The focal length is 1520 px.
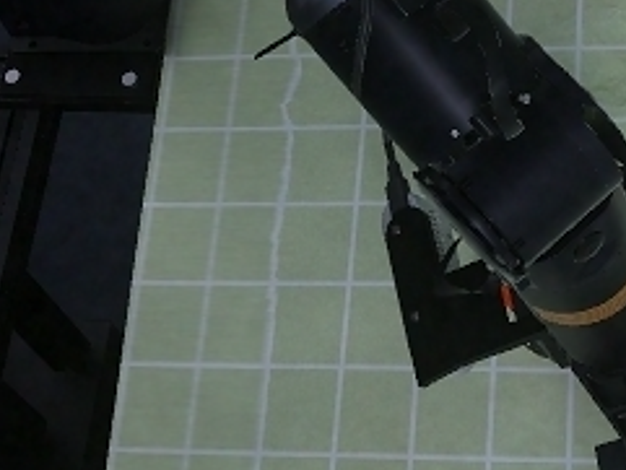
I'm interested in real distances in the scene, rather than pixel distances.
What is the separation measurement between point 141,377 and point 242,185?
0.12 m

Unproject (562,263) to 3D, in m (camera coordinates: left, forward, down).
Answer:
(-0.092, 0.556, 0.010)

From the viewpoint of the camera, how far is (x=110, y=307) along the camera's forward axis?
5.541 ft

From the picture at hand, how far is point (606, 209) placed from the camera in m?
0.55

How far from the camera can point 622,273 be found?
58.4 centimetres

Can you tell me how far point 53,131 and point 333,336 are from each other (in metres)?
0.27

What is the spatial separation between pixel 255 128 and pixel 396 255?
0.20 meters

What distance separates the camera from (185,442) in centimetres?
78.8

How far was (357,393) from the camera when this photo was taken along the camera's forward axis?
78.1 centimetres

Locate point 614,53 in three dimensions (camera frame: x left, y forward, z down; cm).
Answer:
(-16.6, 83.9, -10.0)

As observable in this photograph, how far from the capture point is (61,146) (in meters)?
1.79

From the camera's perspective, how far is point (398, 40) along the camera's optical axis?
0.51m

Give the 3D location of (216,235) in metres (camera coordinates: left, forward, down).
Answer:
(0.053, 0.838, 0.000)

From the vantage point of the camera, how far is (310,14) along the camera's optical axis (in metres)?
0.51

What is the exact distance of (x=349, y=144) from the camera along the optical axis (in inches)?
33.35
